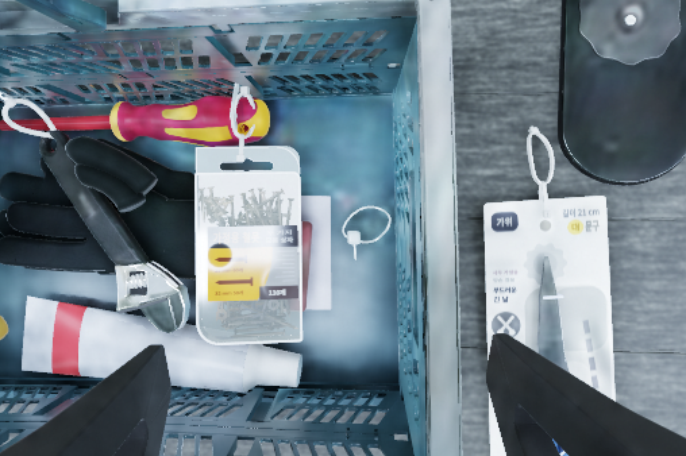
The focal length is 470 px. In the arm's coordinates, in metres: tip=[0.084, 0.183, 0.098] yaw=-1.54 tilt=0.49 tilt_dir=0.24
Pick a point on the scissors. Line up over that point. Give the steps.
Scissors: pixel (530, 302)
Where the gripper would land: (354, 263)
Offset right in the picture ≈ 0.107 m
Offset up in the picture ≈ -0.025 m
Picture right, in the arm's axes = (cos(yaw), sin(yaw)) = (cos(-1.54), sin(-1.54)) = (0.031, -1.000)
Picture up, in the arm's axes = (-sin(yaw), cos(yaw)) = (1.000, 0.031)
Move = offset right × picture right + offset up × picture up = 0.107 × (0.031, -1.000) + (-0.025) × (1.000, 0.031) = (-0.022, -0.108) m
Target = tip + move = (0.084, 0.183) + (-0.022, -0.108) = (0.062, 0.075) m
Distance to move = √((-0.022)² + (-0.108)²) = 0.110 m
Lined up before moving (within 0.02 m)? 0.110 ≥ 0.02, so no
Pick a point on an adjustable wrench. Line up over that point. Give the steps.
Adjustable wrench: pixel (145, 273)
Where the gripper would land: (354, 263)
Offset right in the picture ≈ -0.125 m
Offset up in the picture ≈ -0.002 m
Picture right, in the arm's axes = (cos(yaw), sin(yaw)) = (cos(-1.54), sin(-1.54)) = (0.031, -1.000)
Picture up, in the arm's axes = (-sin(yaw), cos(yaw)) = (1.000, 0.031)
Move = offset right × picture right + offset up × picture up = -0.125 × (0.031, -1.000) + (-0.002) × (1.000, 0.031) = (-0.006, 0.125) m
Target = tip + move = (0.084, 0.183) + (-0.006, 0.125) = (0.078, 0.308) m
Distance to move = √((-0.006)² + 0.125²) = 0.125 m
Lined up before moving (within 0.02 m)? 0.125 ≥ 0.02, so no
